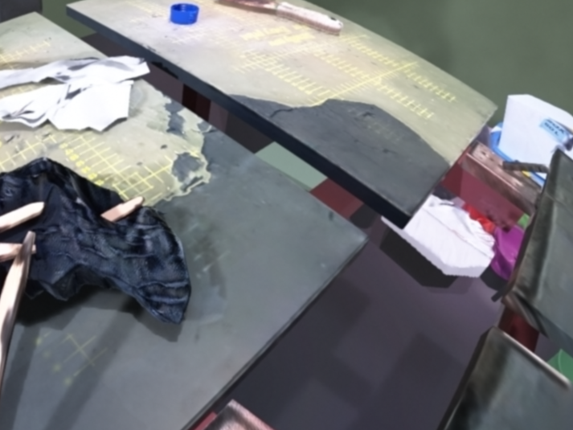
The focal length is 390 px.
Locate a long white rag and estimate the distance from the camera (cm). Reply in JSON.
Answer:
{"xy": [135, 67], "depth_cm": 38.0}

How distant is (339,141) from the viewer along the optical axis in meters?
0.366

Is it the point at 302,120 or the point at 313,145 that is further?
the point at 302,120

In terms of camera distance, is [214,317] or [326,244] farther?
[326,244]

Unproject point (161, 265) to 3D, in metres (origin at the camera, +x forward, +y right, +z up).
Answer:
(0.210, -0.069, -0.027)

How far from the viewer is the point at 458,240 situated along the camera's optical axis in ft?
3.919

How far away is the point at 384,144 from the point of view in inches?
15.03

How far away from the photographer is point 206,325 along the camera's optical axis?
0.693 feet

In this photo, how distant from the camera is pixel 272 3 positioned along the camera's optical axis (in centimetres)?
60.2

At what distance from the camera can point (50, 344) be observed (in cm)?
17.9

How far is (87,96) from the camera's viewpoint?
0.310 metres

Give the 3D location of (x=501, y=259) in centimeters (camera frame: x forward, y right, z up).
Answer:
(125.5, 77.0, -14.7)

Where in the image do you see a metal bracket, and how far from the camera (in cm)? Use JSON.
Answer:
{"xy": [483, 156], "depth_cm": 43.4}

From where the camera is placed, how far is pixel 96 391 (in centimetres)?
17.0

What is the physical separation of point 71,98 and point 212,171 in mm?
153

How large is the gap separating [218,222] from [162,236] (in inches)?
1.93

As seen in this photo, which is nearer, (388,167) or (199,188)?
(199,188)

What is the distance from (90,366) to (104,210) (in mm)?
99

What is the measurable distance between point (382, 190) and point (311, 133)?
8.8cm
